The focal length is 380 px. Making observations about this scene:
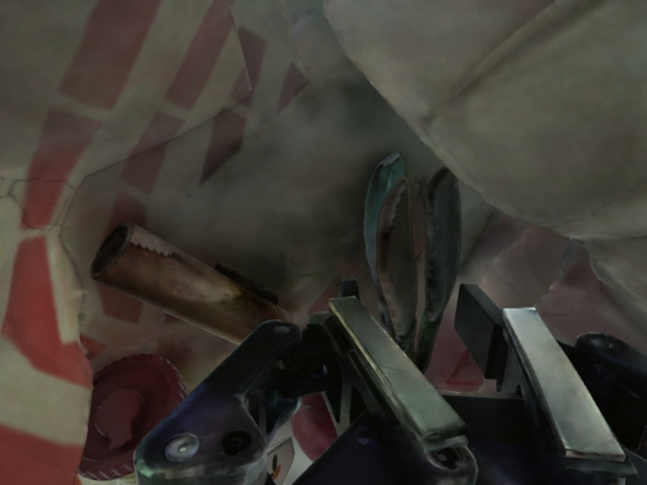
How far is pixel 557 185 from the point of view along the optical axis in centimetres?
9.5

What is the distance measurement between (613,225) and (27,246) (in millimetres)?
177

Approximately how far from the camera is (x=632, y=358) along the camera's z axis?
0.350 feet

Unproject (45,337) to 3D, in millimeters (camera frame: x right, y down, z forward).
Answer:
(-96, 33, 133)

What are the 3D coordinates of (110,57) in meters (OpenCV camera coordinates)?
(-0.040, -0.035, 0.073)

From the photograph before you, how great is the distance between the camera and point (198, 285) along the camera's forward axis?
153mm

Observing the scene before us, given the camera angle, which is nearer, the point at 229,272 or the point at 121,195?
the point at 121,195

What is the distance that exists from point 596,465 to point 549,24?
0.08m

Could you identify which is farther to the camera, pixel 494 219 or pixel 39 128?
pixel 494 219

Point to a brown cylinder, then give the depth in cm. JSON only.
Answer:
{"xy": [160, 278], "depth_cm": 14.2}

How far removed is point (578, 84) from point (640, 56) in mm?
11

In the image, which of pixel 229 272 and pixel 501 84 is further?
pixel 229 272

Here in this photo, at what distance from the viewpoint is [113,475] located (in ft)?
0.47

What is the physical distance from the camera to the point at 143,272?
138mm

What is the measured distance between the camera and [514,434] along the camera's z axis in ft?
0.27

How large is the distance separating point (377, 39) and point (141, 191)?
4.05 inches

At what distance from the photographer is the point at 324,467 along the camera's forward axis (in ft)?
0.24

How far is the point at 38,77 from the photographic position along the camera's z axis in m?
0.06
